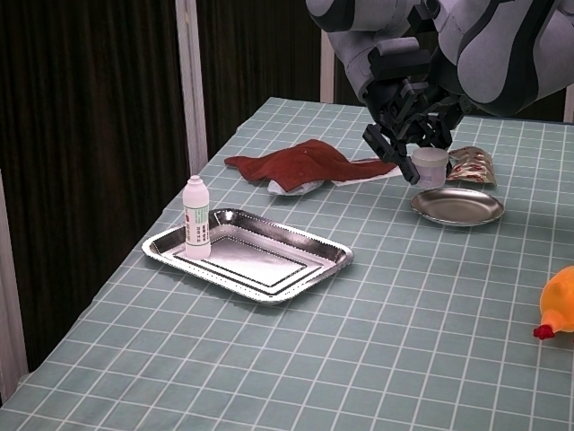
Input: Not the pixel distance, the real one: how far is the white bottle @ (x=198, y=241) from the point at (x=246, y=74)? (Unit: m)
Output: 0.9 m or so.
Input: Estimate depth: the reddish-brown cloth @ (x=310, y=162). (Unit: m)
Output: About 1.6 m.
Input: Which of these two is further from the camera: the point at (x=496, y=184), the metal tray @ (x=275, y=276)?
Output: The point at (x=496, y=184), by depth.
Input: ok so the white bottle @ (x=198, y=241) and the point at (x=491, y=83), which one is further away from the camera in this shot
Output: The white bottle @ (x=198, y=241) is the more distant one.
